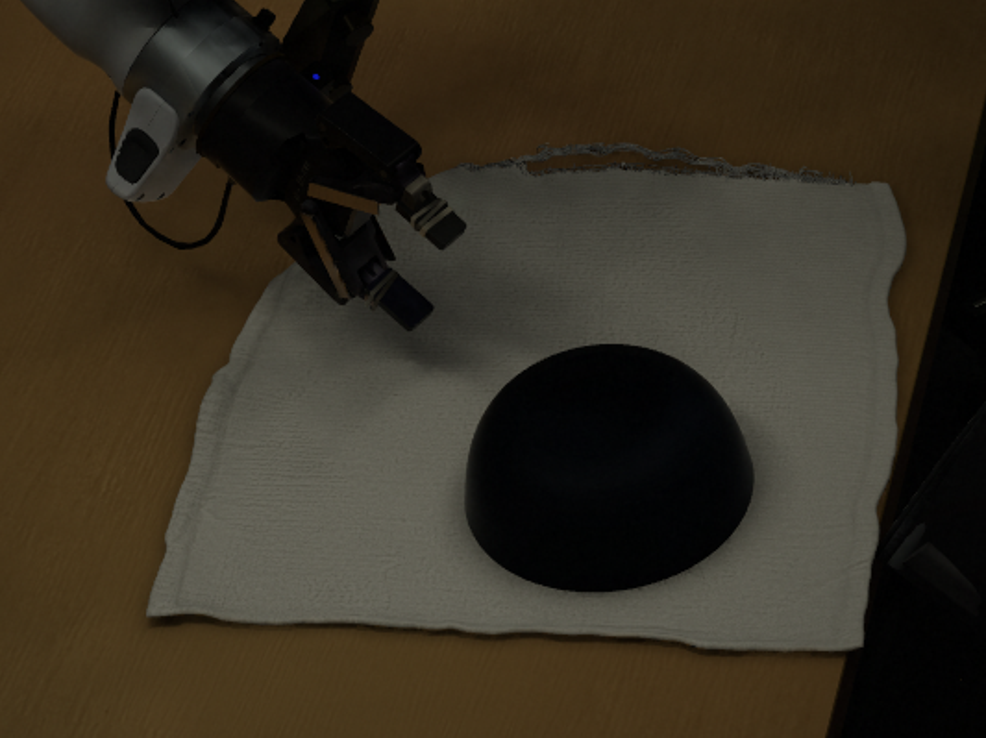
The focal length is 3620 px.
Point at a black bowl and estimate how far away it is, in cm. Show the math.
Location: (578, 459)
Endpoints: (466, 467), (752, 467)
Span in the image = 752 - 466 = 286 px
Actual span ~ 16.6 cm
Depth = focal length * actual span / span in the image = 3620 * 16.6 / 286 = 210.1 cm
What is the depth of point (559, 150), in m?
2.378
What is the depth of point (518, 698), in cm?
202.6
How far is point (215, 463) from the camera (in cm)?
220.1
